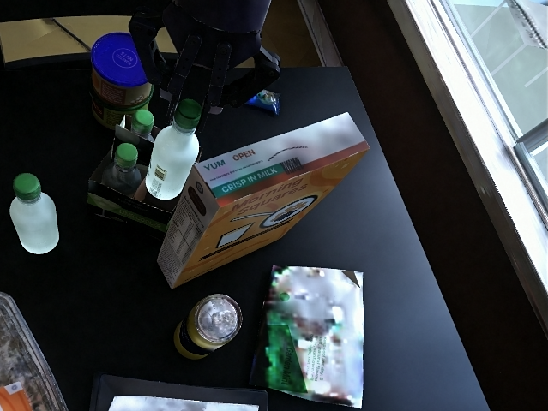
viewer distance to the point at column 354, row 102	37.3 inches
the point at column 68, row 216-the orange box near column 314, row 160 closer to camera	the orange box near column 314, row 160
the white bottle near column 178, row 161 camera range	20.0 inches
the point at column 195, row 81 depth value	33.0 inches
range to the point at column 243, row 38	15.7 inches
